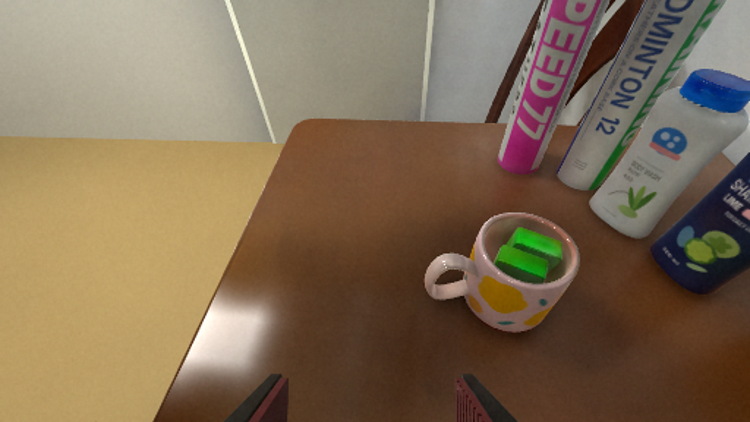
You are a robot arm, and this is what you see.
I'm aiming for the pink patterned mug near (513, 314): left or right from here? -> Easy: right.
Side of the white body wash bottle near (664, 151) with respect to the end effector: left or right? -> Right for the white body wash bottle near (664, 151).
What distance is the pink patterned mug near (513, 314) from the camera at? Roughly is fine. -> About 33 centimetres from the camera.
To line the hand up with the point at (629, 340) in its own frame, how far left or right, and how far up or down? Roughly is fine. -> Shift 28 centimetres to the right and 4 centimetres down.
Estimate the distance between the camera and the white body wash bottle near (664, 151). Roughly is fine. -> Looks like 37 centimetres.
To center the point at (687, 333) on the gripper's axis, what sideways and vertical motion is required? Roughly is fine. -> In the tool frame, pointing the fingers straight at the point at (687, 333) calls for a shift of 35 centimetres to the right and 3 centimetres down.
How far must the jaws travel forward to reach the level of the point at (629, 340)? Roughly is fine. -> About 23 centimetres.
